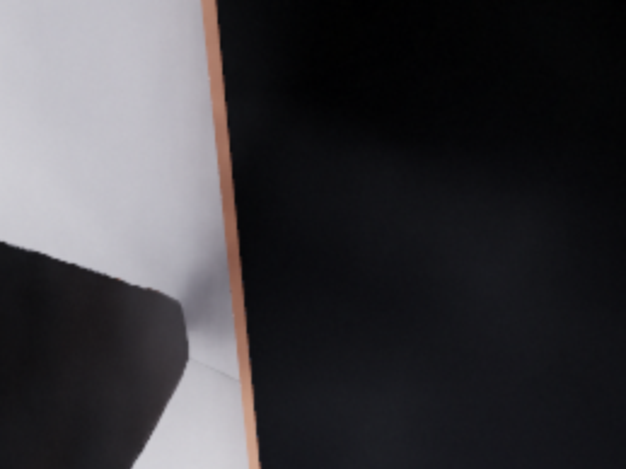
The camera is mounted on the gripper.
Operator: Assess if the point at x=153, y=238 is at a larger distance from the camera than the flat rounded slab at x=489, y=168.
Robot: Yes.
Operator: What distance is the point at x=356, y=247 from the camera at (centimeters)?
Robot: 7.9
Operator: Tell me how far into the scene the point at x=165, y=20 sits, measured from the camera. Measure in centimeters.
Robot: 7.7
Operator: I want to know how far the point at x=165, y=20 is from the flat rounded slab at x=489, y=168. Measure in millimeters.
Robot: 48
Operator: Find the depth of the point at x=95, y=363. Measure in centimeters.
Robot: 7.1
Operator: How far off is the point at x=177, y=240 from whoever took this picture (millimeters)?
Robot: 95
